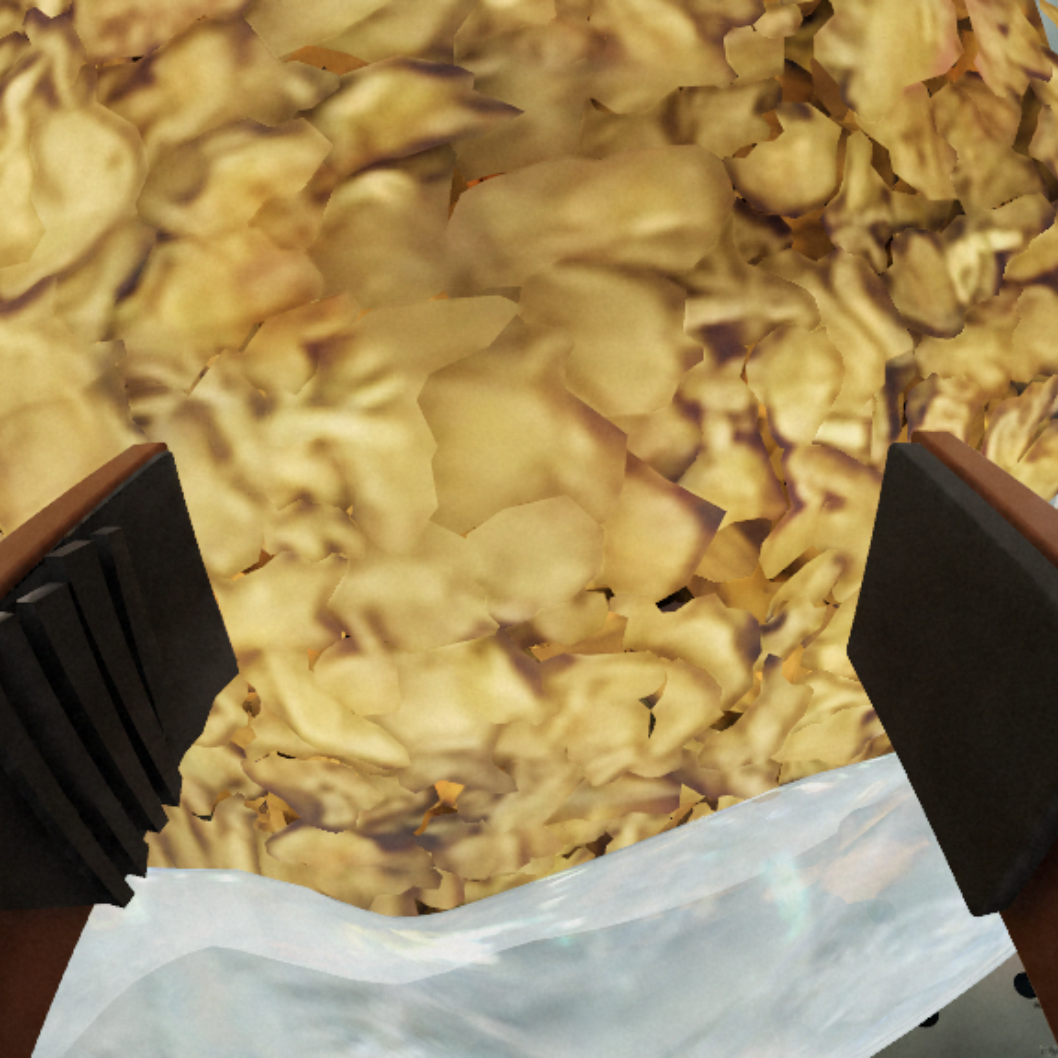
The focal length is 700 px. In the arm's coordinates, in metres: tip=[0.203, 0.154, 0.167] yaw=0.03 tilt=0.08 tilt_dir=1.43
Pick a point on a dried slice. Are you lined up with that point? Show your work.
Dried slice: at (96, 146)
Going straight down, the gripper lands at: (547, 393)
Error right in the picture ≈ -0.097 m
Error up in the picture ≈ 0.061 m
Picture right, in the arm's axes = (cos(yaw), sin(yaw)) = (cos(0.03), sin(0.03)) = (1.000, 0.030)
Picture up, in the arm's axes = (-sin(yaw), cos(yaw)) = (-0.030, 1.000)
Move = error right × picture right + error up × picture up = -0.097 × (1.000, 0.030) + 0.061 × (-0.030, 1.000) = (-0.099, 0.058) m
Target = tip + move = (0.203, 0.154) + (-0.099, 0.058) = (0.104, 0.212) m
Length of the move = √((-0.099)² + 0.058²) = 0.115 m
Lined up (within 0.02 m)? 0.115 ≥ 0.02, so no
